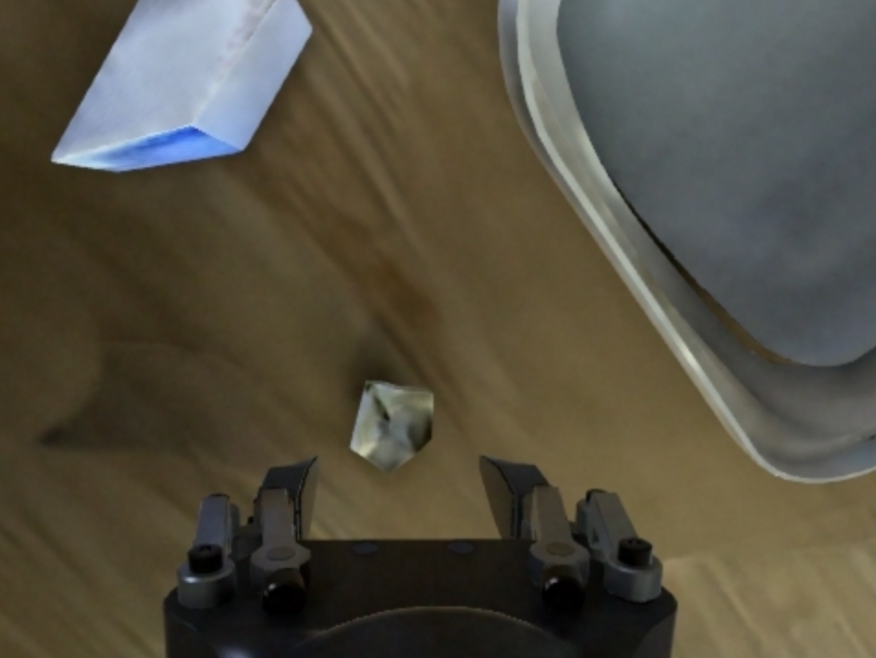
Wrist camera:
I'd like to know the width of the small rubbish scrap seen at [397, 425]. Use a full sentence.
The small rubbish scrap seen at [397, 425] measures 3.3 centimetres across.
